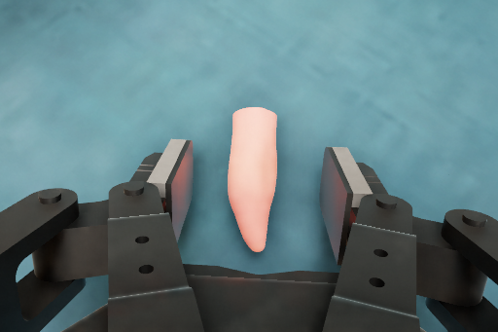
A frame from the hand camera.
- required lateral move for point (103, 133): left
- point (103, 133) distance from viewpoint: 17.0 cm
